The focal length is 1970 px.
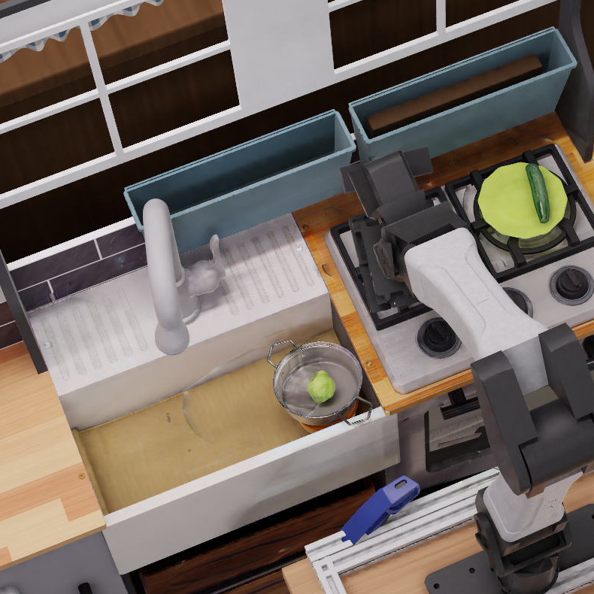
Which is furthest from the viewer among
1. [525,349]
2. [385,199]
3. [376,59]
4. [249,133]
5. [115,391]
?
[249,133]

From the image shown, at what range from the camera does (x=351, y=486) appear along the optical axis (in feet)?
8.030

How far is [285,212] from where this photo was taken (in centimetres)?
218.0

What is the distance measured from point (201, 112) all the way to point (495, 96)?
1.193ft

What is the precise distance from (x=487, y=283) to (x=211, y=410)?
0.592 meters

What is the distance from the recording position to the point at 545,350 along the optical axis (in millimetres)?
1652

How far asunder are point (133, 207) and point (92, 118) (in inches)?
7.01

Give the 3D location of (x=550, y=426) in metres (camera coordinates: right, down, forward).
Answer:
(0.212, 0.109, 1.653)

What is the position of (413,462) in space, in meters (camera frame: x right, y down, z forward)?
(0.139, 0.198, 2.357)

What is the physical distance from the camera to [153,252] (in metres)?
1.946

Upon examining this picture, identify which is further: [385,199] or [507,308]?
[385,199]

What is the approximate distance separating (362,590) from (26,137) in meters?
0.622

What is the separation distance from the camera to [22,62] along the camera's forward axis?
6.848 feet

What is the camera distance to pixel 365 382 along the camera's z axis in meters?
2.180

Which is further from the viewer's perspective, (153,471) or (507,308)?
(153,471)

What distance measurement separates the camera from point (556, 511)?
1.849 metres

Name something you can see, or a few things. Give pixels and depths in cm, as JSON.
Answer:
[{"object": "faucet", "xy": [161, 228], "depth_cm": 195.8}, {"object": "stove knob", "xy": [437, 333], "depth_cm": 212.2}, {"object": "tap lever", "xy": [200, 270], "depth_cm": 214.5}, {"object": "silver metal pot", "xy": [301, 368], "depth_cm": 219.7}, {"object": "dark green vegetable", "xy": [539, 198], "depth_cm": 216.4}]

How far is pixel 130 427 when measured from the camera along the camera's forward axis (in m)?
2.240
